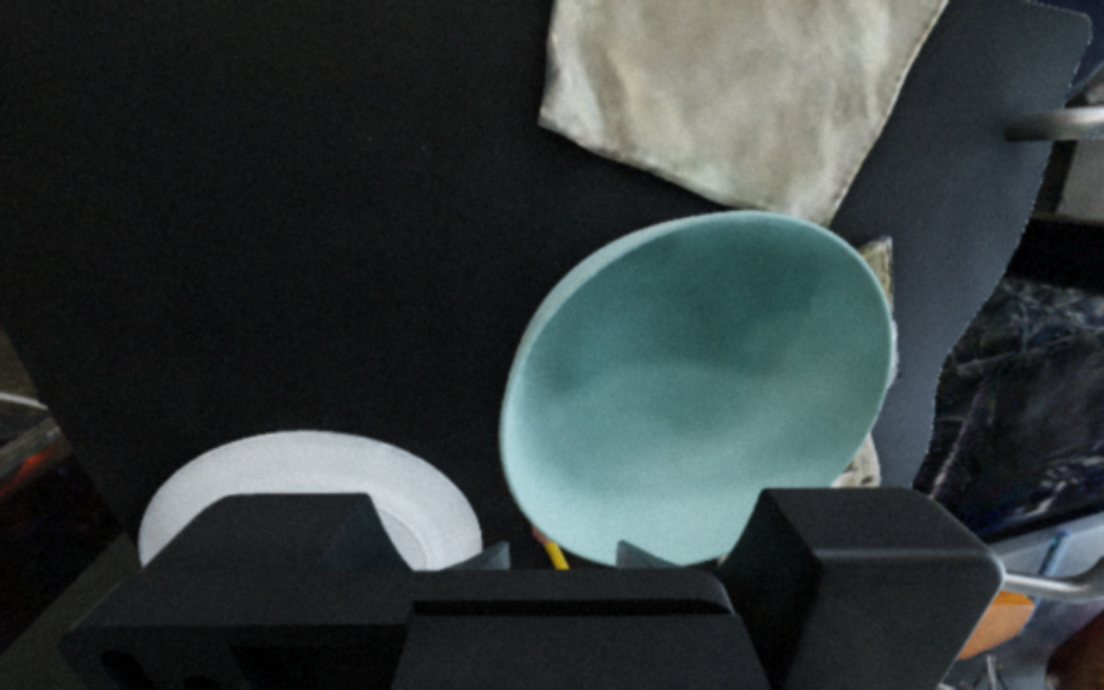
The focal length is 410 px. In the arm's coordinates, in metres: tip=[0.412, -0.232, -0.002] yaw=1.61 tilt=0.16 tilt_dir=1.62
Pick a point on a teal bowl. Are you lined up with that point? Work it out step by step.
Teal bowl: at (633, 416)
Where the gripper would land: (538, 434)
Offset right in the image ≈ 0.061 m
Offset up in the image ≈ -0.010 m (measured in the arm's xy plane; from this camera angle, the point appears above the landing spot)
Image right, in the arm's axes = (cos(yaw), sin(yaw)) = (cos(1.61), sin(1.61)) = (-0.039, 0.999)
Image up, in the arm's axes = (-sin(yaw), cos(yaw)) = (-0.999, -0.039)
Move = offset right × image right + offset up × image up = 0.061 × (-0.039, 0.999) + (-0.010) × (-0.999, -0.039) = (0.008, 0.061) m
Target = tip + move = (0.412, -0.232) + (0.008, 0.061) = (0.420, -0.171) m
Length of the move = √(0.008² + 0.061²) = 0.062 m
Lined up (within 0.02 m)? 0.062 ≥ 0.02, so no
